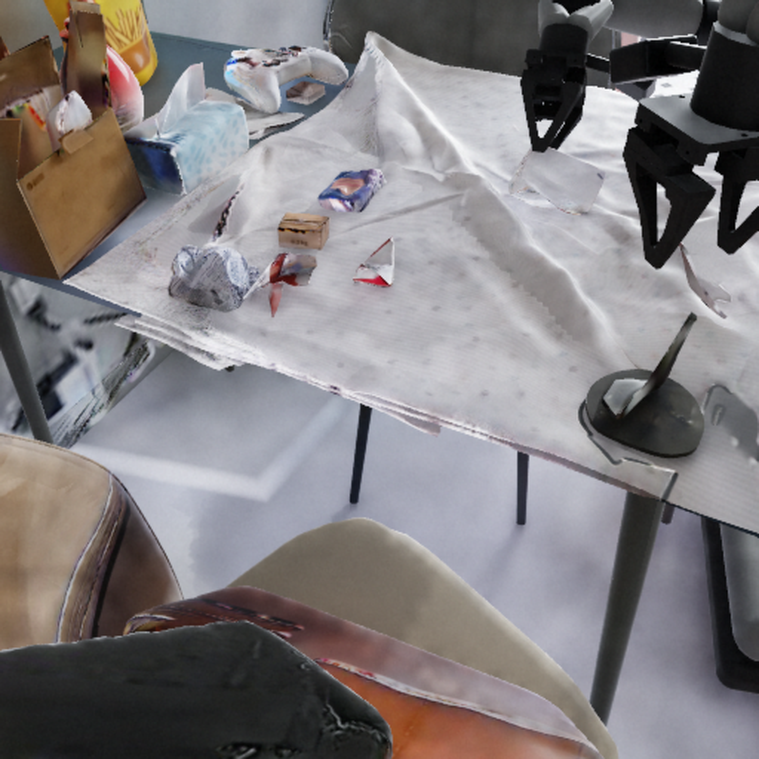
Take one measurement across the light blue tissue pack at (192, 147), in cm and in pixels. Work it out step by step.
Actual size: about 9.9 cm
Edges: (160, 110), (216, 174)
Size in the image = sqrt((216 - 160)^2 + (174 - 110)^2) = 85 px
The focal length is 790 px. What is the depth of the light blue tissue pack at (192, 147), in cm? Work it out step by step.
Distance from the camera = focal length * actual size / size in the image = 790 * 9.9 / 85 = 92.0 cm
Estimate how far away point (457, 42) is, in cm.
134.6
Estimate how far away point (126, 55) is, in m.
1.14
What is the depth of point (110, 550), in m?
0.66
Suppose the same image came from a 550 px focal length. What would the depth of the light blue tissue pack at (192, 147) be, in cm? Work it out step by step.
Distance from the camera = focal length * actual size / size in the image = 550 * 9.9 / 85 = 64.1 cm
